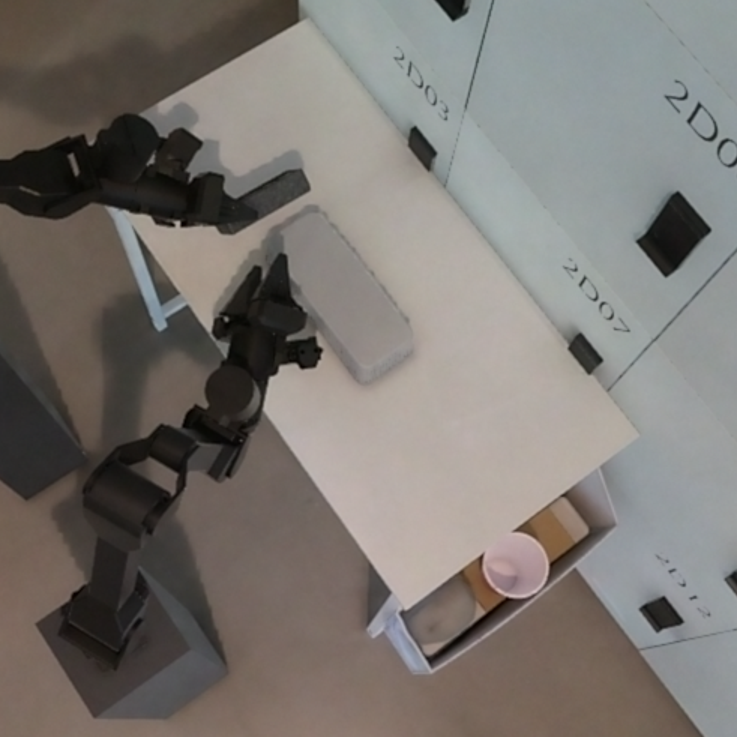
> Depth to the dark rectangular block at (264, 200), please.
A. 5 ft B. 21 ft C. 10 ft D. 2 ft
A
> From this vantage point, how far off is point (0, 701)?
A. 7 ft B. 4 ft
A
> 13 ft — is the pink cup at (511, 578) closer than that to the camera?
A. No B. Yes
B
